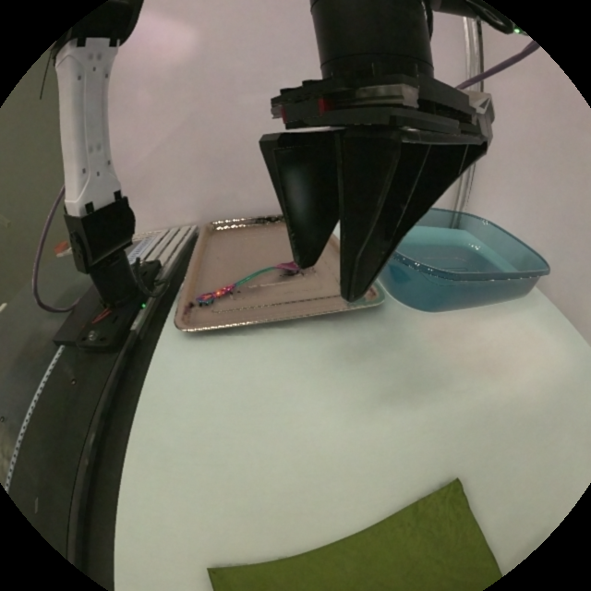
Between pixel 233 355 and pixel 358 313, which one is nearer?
pixel 233 355

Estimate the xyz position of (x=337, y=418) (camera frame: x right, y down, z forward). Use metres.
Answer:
(0.035, 0.104, 0.183)

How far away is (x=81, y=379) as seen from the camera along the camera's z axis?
18.9 cm

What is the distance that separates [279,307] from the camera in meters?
0.297

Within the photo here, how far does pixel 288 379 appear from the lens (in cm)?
21.6

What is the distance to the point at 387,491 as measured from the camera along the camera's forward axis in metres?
0.128

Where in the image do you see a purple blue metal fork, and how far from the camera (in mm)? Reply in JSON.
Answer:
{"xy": [291, 264], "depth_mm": 373}

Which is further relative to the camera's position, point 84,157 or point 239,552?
point 84,157

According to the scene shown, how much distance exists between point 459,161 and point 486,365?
0.244 m

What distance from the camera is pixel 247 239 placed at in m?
0.458

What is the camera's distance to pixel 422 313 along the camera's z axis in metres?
0.288

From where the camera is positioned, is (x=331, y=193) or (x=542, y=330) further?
(x=542, y=330)

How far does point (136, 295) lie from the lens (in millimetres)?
286

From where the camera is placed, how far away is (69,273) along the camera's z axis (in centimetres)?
38.4

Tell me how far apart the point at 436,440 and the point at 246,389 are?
17.8 centimetres

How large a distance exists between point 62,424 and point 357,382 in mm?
314

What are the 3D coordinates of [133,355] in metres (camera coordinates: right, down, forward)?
(-0.203, 0.076, 0.249)

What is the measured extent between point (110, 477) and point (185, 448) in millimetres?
95
